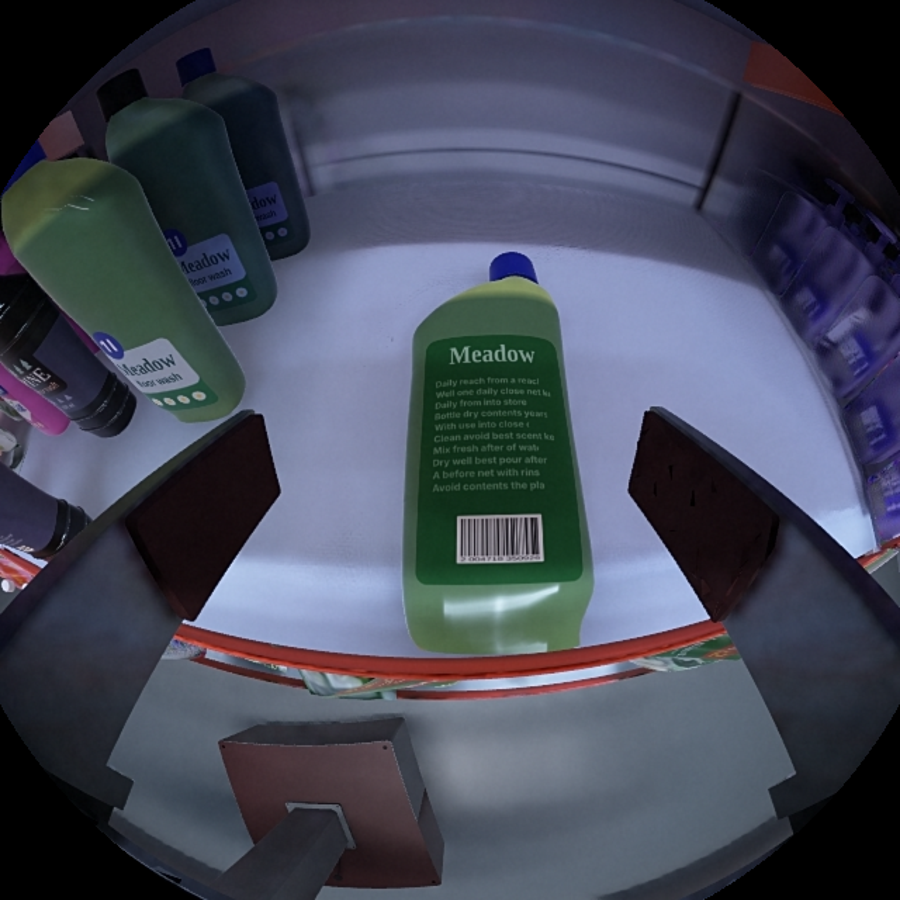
Prompt: Figure out the three-component gripper-frame offset to the green bottle near (x=487, y=509).
Response: right 13 mm, down 44 mm and forward 41 mm

Prompt: The point at (x=560, y=575): how far above or below the gripper axis, as the wrist camera sees it?
Response: down 60 mm

Prompt: Homework: in the wrist camera image, how far above or below the gripper axis is the point at (x=509, y=266)?
Response: up 50 mm

Prompt: how much distance between gripper fingers and the point at (x=166, y=310)
Response: about 158 mm

